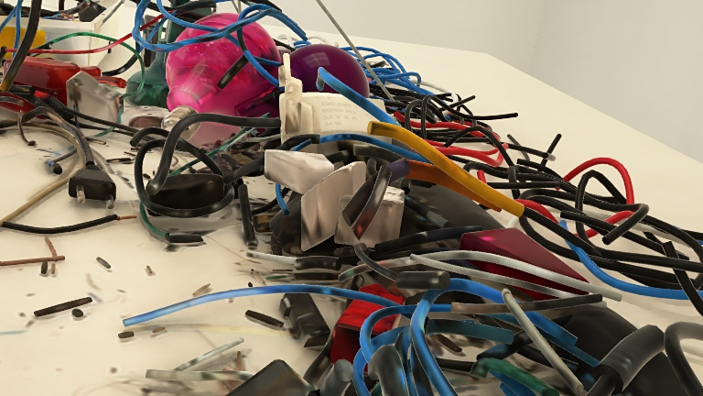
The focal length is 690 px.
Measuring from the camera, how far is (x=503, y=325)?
0.31 m

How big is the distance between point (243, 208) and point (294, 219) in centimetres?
3.5

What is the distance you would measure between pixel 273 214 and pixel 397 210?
9.7cm

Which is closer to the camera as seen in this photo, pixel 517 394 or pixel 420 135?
pixel 517 394

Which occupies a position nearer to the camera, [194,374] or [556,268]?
[194,374]

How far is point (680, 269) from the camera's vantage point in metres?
0.35

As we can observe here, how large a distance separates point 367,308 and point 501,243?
81 millimetres

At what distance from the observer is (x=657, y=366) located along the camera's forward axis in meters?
0.27

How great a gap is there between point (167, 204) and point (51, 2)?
2.126 feet

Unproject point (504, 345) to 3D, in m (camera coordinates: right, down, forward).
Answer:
(0.063, 0.060, 0.281)

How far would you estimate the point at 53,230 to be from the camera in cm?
34.9

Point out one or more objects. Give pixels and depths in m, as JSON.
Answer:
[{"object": "small black block", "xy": [297, 314], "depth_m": 0.300}, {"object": "power cord", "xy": [95, 186], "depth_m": 0.388}, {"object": "thin brown wire", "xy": [6, 263], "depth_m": 0.313}]

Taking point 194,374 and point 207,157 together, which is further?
point 207,157

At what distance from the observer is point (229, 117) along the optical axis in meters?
0.38

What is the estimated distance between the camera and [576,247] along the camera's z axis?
1.320ft

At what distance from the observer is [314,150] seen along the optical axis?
43.6cm

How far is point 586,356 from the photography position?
10.16 inches

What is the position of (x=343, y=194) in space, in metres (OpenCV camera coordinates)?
(-0.004, -0.002, 0.340)
